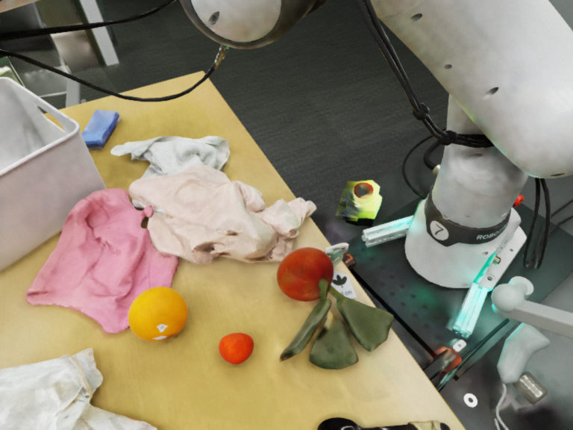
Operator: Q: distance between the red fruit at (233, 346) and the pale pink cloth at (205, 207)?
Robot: 8.7 in
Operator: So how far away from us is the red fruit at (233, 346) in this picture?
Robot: 19.0 in
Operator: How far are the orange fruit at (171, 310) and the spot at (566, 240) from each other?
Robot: 27.8 in
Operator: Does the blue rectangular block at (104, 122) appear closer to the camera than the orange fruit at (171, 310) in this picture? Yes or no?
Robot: no
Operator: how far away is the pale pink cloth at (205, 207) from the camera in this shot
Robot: 23.6 in
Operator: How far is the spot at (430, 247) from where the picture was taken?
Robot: 24.5 in
